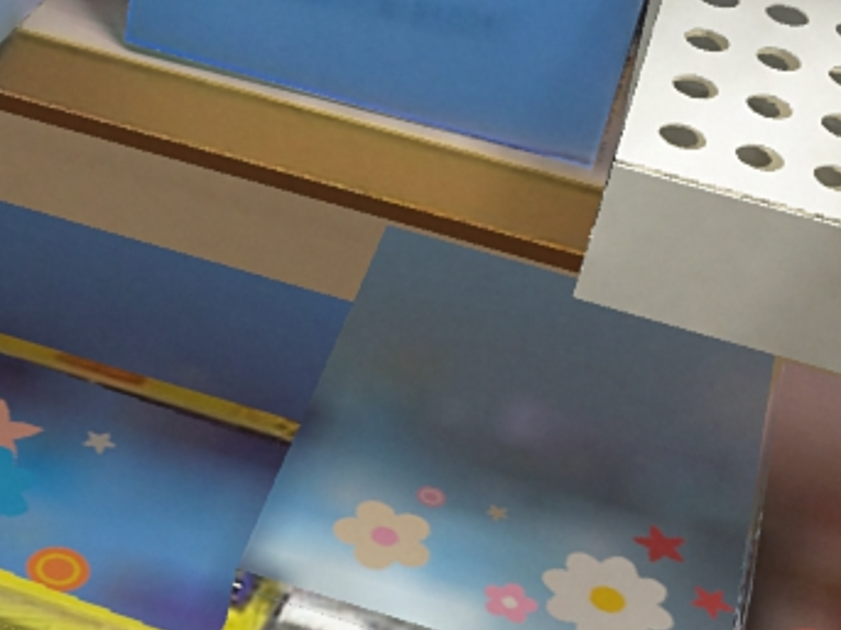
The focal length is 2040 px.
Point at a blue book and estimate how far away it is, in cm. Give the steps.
Position in the image: (501, 474)
Edges: (309, 402), (747, 538)
Apparent size = √((747 − 309)² + (538 − 402)²) = 459 px
Real size ≈ 15.6 cm
Depth = focal length × real size ÷ apparent size = 2040 × 15.6 ÷ 459 = 69.3 cm
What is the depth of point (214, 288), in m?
0.82
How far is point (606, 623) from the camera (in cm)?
65.0
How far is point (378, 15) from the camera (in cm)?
53.9
